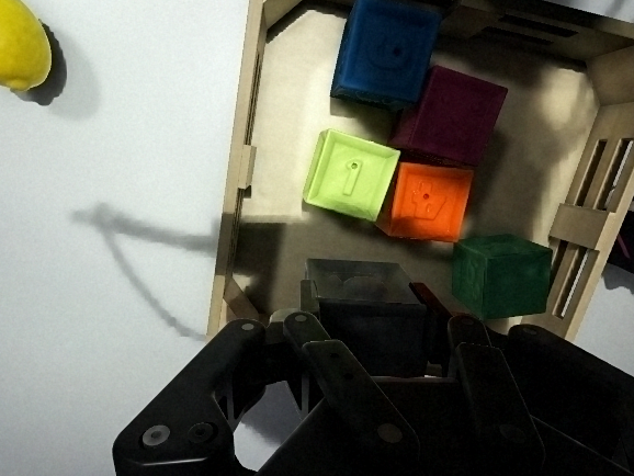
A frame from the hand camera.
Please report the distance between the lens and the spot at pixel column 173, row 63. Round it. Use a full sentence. The distance between the lens and the spot at pixel column 173, row 63 is 11 inches.
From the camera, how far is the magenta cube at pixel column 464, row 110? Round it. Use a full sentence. From the viewpoint of this photo, the magenta cube at pixel column 464, row 110 is 9 inches away.
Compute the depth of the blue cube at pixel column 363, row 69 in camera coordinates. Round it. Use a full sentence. Looking through the camera, the blue cube at pixel column 363, row 69 is about 9 inches away.
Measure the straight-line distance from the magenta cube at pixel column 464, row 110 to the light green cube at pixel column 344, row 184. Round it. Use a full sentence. A string stretched from the magenta cube at pixel column 464, row 110 to the light green cube at pixel column 344, row 184 would measure 4 inches.
